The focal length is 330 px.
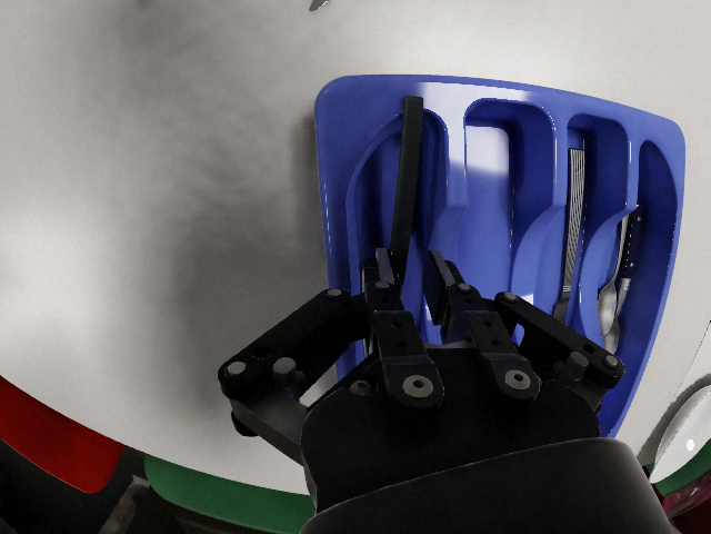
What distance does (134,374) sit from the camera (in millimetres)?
258

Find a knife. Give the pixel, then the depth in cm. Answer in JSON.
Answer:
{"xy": [578, 172], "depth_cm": 19.6}

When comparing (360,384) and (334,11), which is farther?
(334,11)

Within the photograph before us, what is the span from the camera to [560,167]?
6.30 inches

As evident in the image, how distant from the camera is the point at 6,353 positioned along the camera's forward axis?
0.869ft

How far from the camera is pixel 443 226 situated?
19.1cm

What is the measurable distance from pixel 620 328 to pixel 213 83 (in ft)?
1.308

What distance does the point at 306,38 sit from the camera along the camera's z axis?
17.8 cm

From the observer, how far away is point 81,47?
0.166m

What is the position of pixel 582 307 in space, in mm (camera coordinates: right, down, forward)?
(188, 33, 223)

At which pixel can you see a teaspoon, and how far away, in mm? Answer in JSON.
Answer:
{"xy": [629, 260], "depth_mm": 210}

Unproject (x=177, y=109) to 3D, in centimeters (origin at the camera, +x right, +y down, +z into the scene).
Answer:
(-12.7, -11.2, 19.0)

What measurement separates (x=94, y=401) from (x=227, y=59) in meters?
0.382

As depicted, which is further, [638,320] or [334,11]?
[638,320]

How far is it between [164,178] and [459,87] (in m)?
0.205

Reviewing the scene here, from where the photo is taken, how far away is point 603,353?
87mm

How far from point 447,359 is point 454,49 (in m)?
0.200

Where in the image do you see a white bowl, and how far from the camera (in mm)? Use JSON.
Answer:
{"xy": [674, 441], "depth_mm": 313}

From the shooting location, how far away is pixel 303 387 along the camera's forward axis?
9.0 cm

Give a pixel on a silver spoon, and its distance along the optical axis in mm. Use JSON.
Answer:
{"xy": [606, 296], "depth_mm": 229}

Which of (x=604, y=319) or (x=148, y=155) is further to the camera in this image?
(x=604, y=319)
